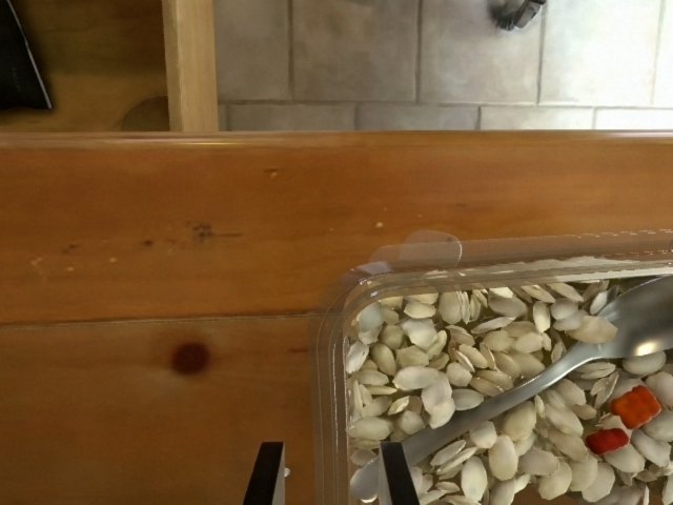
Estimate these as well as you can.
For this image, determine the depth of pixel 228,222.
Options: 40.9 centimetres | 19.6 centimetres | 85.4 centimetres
19.6 centimetres
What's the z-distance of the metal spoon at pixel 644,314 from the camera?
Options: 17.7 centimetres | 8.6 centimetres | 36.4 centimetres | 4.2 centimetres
17.7 centimetres
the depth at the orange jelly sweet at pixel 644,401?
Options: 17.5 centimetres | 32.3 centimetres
17.5 centimetres
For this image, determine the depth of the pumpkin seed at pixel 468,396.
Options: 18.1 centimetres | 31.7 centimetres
18.1 centimetres
